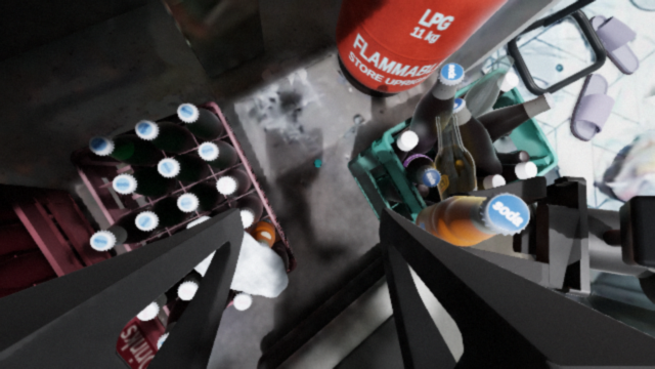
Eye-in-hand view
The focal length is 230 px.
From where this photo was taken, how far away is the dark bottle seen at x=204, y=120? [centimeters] 39.3 centimeters
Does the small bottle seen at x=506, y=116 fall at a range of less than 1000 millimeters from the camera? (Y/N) Y
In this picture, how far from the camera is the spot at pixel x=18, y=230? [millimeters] 400 millimeters
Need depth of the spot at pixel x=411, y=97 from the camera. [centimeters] 72.3 centimeters
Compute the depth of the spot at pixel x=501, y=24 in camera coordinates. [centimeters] 53.8 centimeters
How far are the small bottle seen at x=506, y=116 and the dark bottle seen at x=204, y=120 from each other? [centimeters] 52.3 centimeters
